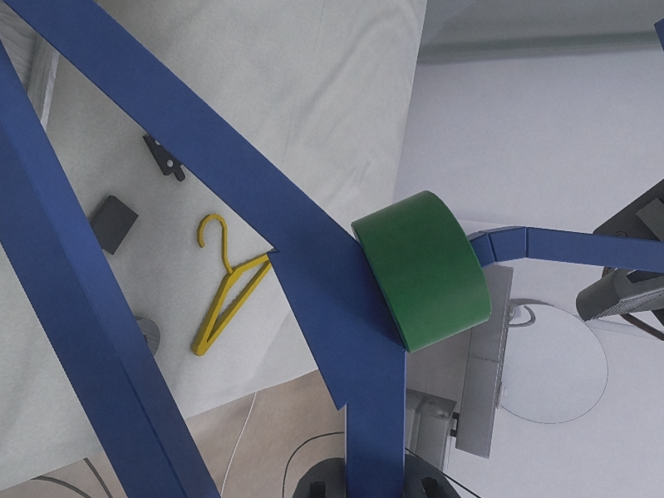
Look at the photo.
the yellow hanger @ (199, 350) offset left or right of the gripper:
15.8 cm left
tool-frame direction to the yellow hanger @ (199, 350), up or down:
down
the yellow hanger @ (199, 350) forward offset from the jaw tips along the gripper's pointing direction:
36.6 cm
